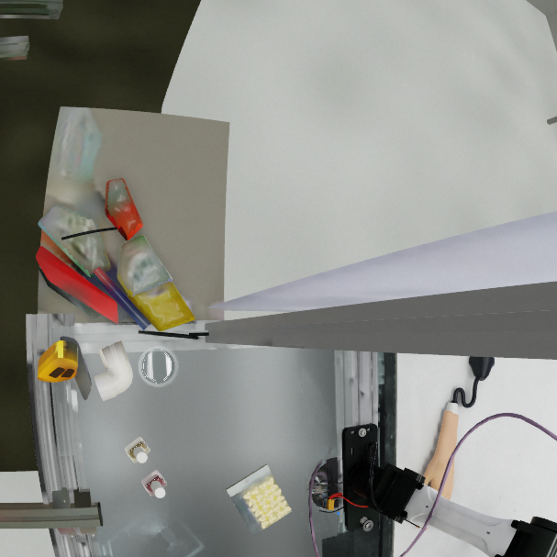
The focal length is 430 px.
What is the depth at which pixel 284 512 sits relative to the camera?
0.641 meters

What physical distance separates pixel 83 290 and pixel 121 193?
14.9 centimetres

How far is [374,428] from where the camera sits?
728 millimetres

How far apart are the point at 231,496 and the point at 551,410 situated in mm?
904

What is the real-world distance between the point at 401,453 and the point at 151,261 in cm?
57.6

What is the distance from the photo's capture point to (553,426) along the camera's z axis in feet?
3.175

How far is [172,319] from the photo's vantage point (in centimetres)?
60.6

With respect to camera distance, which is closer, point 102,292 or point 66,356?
point 66,356

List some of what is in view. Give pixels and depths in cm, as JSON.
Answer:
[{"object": "red stapler", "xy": [62, 272], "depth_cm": 55.2}]

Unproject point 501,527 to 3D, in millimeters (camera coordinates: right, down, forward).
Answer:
(281, 315, 428)

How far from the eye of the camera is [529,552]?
37.0 centimetres

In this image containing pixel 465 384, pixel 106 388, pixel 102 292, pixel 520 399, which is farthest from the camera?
pixel 520 399

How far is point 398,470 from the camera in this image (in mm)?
634

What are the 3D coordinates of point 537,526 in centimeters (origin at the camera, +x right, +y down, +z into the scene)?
(31.0, 29.6, 38.7)

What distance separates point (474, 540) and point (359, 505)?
28.3 cm

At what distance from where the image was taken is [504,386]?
891 mm

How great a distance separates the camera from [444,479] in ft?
1.664

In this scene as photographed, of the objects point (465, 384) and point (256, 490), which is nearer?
point (256, 490)
